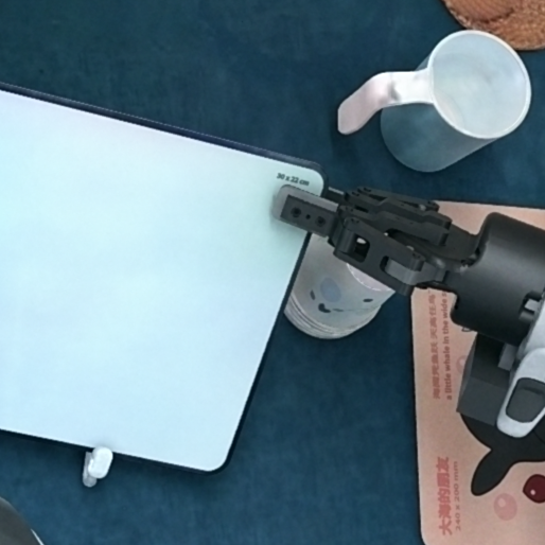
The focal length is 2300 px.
Q1. Jaw opening for the light blue mug?
A1. 0.12 m

Q2. What's the camera depth reading for the light blue mug?
A2. 1.65 m

